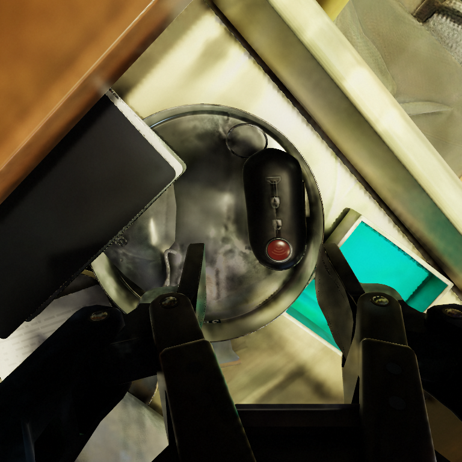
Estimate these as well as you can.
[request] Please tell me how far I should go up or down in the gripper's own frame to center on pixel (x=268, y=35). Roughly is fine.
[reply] 9 cm up
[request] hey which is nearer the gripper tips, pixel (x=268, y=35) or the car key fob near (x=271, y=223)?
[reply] the car key fob
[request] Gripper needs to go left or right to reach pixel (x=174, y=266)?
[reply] left
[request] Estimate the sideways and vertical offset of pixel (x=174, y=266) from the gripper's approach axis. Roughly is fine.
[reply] 5 cm to the left and 4 cm down
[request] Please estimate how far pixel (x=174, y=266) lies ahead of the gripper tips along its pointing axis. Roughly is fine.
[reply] 6 cm
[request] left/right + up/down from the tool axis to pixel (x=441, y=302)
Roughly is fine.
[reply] 12 cm to the right and 6 cm down
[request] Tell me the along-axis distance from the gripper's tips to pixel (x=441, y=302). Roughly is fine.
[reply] 5 cm
